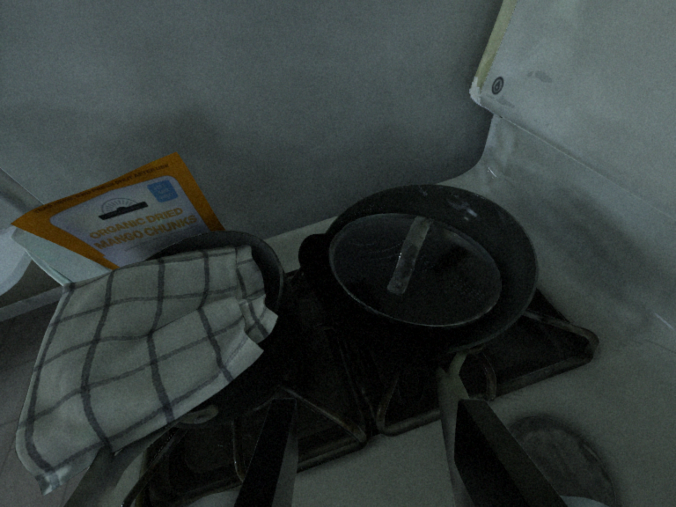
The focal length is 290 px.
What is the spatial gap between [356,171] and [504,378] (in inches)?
12.59

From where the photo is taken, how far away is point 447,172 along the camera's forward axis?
1.622 feet

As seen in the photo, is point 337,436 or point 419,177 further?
point 419,177

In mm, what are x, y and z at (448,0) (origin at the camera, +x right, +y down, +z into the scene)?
(120, -275, 321)

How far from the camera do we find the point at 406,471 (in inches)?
9.72

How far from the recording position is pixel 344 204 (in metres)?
0.481

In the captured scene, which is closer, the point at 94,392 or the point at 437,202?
the point at 94,392

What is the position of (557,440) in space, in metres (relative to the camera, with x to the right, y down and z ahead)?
(0.175, 0.149, 0.235)

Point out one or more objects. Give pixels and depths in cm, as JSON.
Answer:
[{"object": "pot lid", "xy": [438, 265], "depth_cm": 28.0}, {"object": "grate", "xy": [355, 429], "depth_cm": 24.3}, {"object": "checked towel", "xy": [109, 348], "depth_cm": 21.1}]

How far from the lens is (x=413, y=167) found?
18.38 inches

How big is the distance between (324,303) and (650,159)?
0.874 feet

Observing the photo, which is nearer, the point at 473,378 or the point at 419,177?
the point at 473,378

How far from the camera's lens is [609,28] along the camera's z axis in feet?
0.742

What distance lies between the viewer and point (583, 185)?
313 millimetres

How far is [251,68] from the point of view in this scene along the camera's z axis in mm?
315

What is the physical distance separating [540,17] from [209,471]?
1.741ft

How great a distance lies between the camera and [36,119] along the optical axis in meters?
0.295

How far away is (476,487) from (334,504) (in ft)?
0.747
